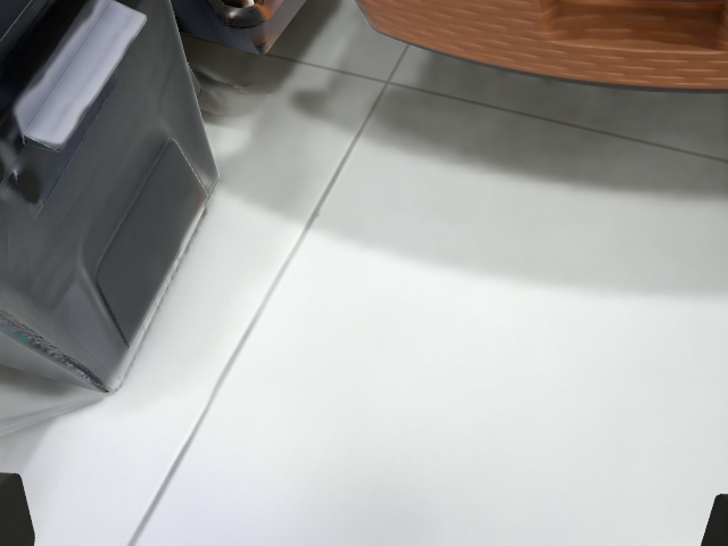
distance left right from fingers to point (106, 16), in mm? Return JSON. Use signs: + is right. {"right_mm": -151}
distance left right from fingers to the black storage bin at (54, 345), in mm? Return JSON. Positive means right. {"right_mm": -206}
distance left right from fingers to point (549, 33), in mm? Return JSON. Use signs: + is right. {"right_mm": 109}
distance left right from fingers to point (60, 158), in mm? Return JSON. Count right as positive. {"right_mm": -182}
Guess how far the black storage bin at (54, 345) is from the lens. (in mm) Return JSON. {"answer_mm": 495}
